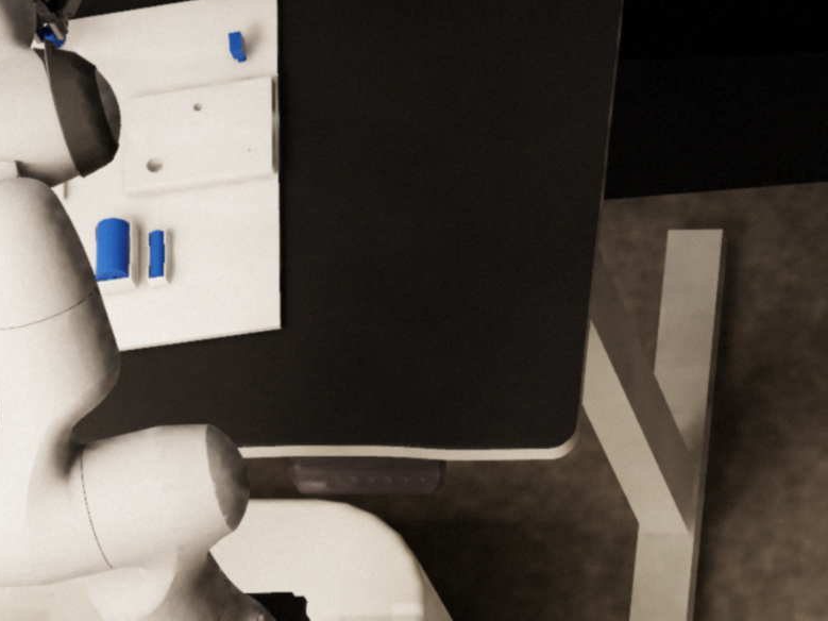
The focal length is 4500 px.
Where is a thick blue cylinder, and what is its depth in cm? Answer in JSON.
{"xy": [117, 252], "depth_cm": 433.8}
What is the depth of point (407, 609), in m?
4.634
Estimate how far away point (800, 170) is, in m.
5.083
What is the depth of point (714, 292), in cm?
501.6
